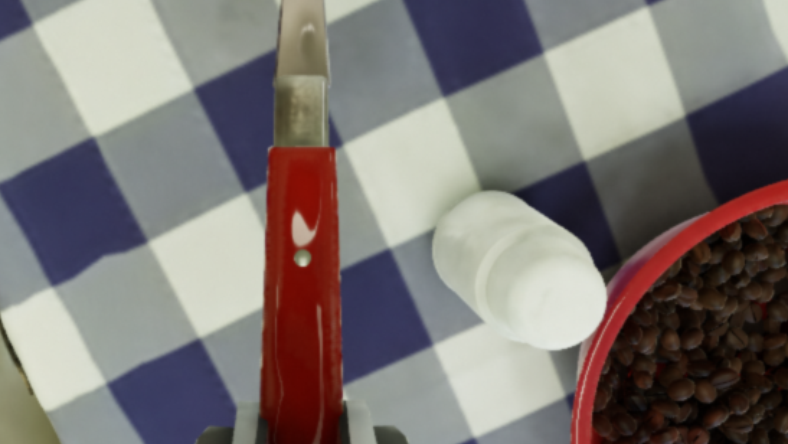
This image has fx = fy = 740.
Work out how the tool tip must move in its own frame to touch the white container at pixel (536, 264). Measure in centimeters. Just the number. Positive means left and down and forward. Answer: [-6.9, -2.5, +6.3]
